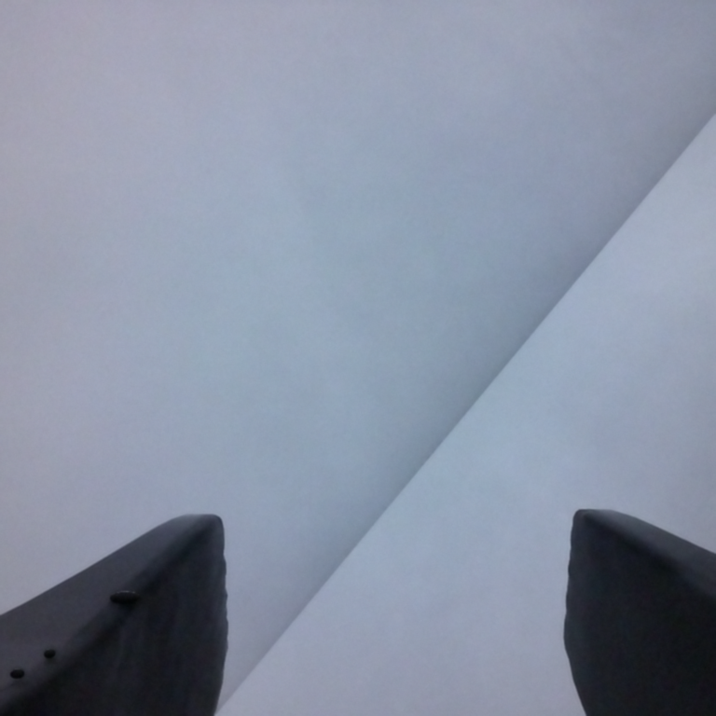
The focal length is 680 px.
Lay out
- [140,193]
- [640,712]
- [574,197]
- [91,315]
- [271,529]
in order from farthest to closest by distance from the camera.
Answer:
1. [271,529]
2. [574,197]
3. [91,315]
4. [140,193]
5. [640,712]

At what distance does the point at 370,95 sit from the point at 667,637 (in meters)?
0.489

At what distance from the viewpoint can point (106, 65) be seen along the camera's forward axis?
0.456 meters

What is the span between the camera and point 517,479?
21.59 inches

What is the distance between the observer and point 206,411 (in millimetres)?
593

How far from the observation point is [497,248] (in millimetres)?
582

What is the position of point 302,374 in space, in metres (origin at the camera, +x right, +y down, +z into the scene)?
(-0.049, 0.014, 0.597)

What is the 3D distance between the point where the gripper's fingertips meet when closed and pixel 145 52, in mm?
457

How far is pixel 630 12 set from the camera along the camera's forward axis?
1.691 ft

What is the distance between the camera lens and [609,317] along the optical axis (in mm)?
549

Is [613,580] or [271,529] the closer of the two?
[613,580]

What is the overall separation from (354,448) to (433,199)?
0.243m

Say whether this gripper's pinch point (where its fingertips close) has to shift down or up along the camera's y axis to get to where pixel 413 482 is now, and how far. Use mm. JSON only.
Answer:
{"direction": "down", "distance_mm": 91}

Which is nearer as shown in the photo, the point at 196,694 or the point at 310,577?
the point at 196,694

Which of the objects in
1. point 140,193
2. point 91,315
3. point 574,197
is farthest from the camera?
point 574,197

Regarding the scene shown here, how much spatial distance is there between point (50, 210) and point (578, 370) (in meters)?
0.420

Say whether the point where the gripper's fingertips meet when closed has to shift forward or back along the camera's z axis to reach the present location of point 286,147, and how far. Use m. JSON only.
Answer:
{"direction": "forward", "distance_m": 0.411}

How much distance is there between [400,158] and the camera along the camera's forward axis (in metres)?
0.528

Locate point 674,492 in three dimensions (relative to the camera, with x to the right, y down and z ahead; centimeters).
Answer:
(20.0, 8.5, 43.1)

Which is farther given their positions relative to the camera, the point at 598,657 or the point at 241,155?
the point at 241,155

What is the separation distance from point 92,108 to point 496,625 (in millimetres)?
463

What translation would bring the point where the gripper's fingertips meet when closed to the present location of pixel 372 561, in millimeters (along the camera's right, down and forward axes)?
(8, 166, 561)

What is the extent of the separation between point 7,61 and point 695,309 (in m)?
0.495

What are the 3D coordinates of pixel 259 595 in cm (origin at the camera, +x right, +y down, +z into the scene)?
(-10.2, 24.6, 70.5)

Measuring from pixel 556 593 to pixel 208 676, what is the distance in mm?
433

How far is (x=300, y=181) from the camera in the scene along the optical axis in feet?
1.705

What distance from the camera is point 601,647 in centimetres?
8.0
